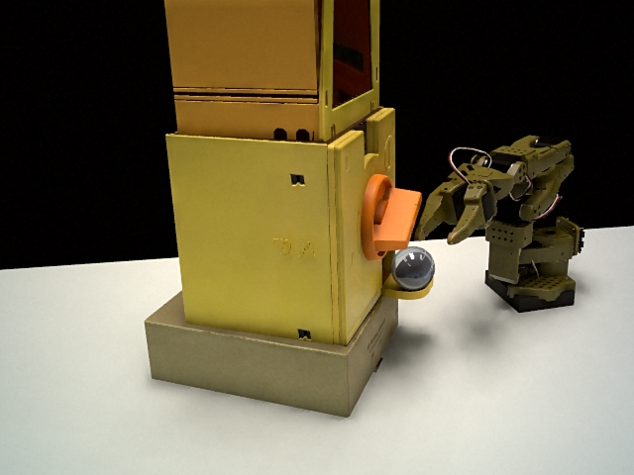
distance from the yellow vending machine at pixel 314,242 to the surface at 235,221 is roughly 8.3 centimeters
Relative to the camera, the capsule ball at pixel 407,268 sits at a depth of 80.0 centimeters.
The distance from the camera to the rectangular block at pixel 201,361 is 77.0 centimeters.
